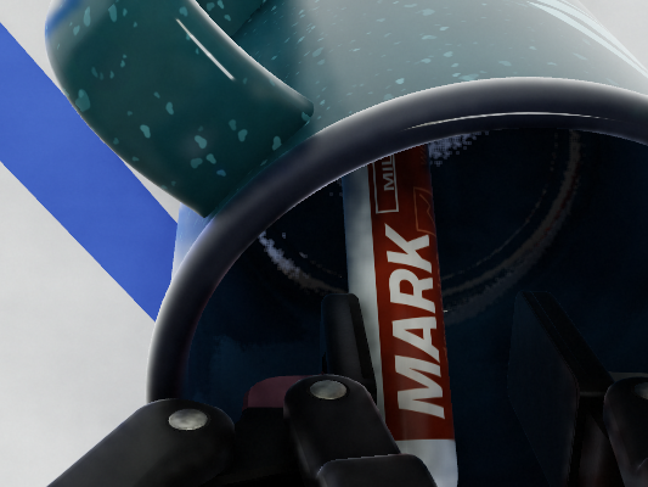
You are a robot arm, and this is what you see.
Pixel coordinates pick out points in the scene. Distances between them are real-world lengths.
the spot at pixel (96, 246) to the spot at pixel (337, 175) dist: 124 millimeters
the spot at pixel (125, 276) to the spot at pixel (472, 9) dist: 120 millimeters
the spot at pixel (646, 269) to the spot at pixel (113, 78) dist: 116 millimeters
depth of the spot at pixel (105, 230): 223 millimeters
